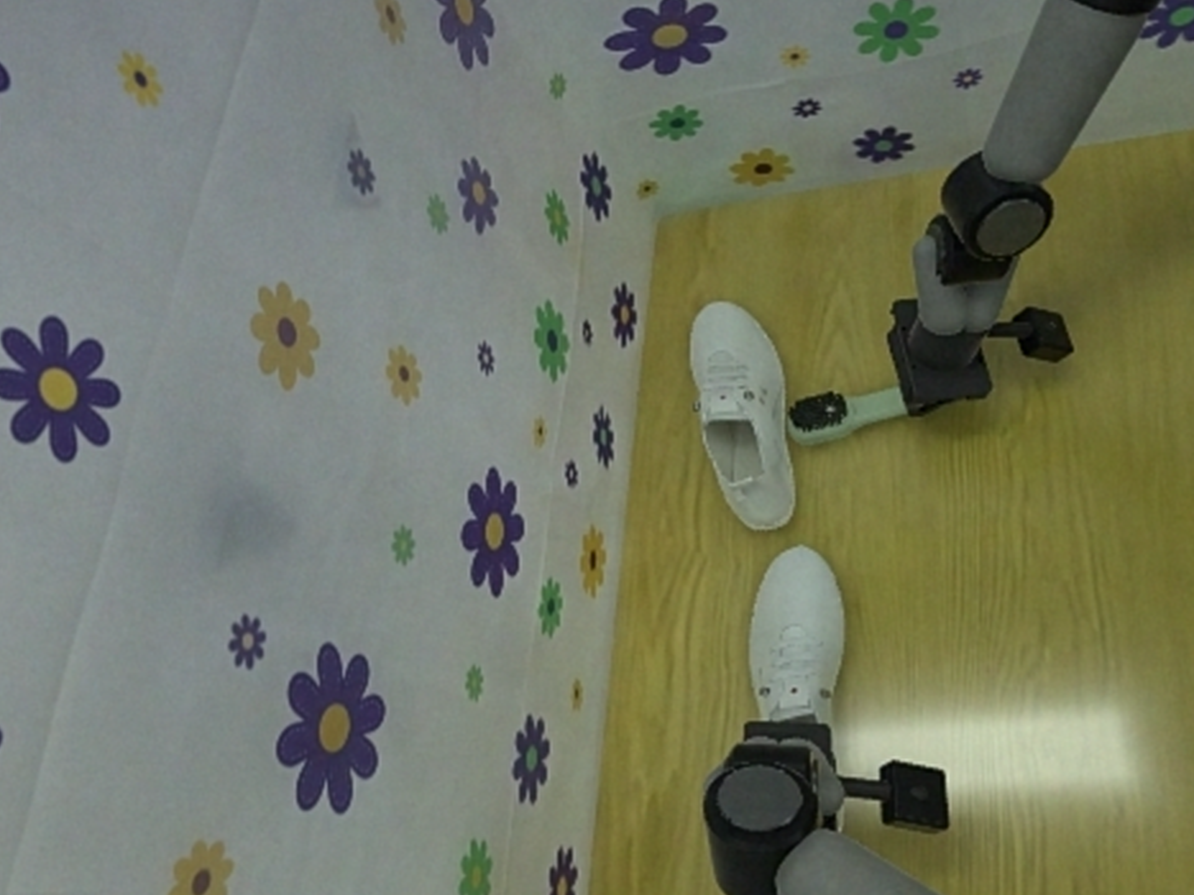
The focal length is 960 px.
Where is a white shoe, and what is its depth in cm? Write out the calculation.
Position in the image: (783, 640)
Edges: (749, 645), (843, 652)
Span in pixels = √((843 − 749)² + (652 − 645)²) = 94 px
Actual span ≈ 8.4 cm
Depth = focal length × actual span / span in pixels = 960 × 8.4 / 94 = 85.8 cm
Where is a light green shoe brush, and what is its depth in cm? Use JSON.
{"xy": [821, 412], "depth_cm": 92.2}
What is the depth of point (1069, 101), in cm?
61.9
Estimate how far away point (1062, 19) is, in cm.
59.4
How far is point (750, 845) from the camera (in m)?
0.512
